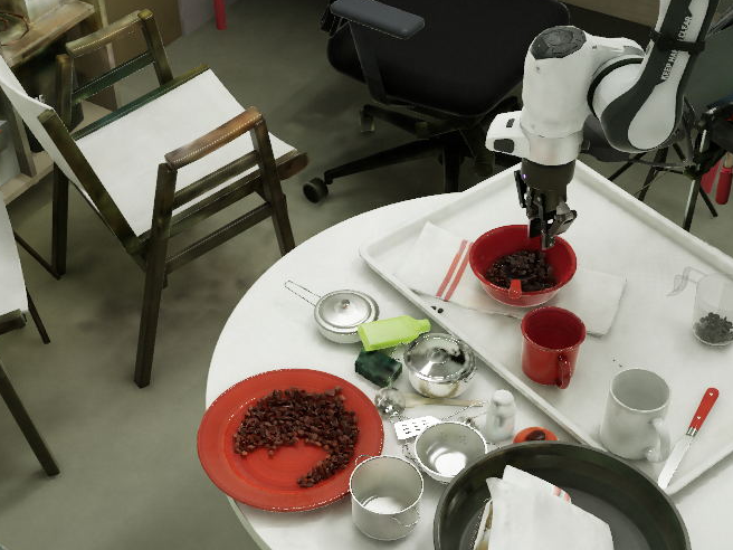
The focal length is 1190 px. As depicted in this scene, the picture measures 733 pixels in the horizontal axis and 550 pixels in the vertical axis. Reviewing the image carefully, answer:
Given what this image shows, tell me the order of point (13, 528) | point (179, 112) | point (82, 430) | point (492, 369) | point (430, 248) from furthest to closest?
point (179, 112) > point (82, 430) > point (13, 528) > point (430, 248) > point (492, 369)

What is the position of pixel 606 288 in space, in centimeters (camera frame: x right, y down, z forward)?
(37.4, 2.2, 188.5)

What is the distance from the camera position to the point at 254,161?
2.53 meters

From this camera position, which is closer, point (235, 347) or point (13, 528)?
point (235, 347)

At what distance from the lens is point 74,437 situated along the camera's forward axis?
2617 millimetres

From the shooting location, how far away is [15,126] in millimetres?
3013

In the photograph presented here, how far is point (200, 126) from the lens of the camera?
2826 millimetres

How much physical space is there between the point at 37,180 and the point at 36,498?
985 mm

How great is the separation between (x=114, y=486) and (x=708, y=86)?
1.44 m

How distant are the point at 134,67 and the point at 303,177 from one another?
0.66 metres

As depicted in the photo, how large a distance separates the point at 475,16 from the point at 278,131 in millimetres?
740

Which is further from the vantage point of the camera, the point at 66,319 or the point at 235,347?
the point at 66,319

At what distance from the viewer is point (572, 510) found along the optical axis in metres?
1.48

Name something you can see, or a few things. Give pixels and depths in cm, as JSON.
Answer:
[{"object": "wooden armchair", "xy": [139, 182], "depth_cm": 273.3}, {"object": "red plate", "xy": [222, 419], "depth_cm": 167.3}, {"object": "red mug", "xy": [552, 341], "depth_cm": 178.2}, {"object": "white mug", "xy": [640, 426], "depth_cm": 158.9}, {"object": "steel pot", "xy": [437, 388], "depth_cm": 170.6}, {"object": "office chair", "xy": [447, 77], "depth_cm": 282.2}]

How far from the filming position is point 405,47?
9.602 feet

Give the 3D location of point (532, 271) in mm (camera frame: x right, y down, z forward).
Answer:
(262, -6, 1906)

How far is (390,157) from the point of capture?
314.9 centimetres

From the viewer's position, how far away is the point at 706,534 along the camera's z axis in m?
1.55
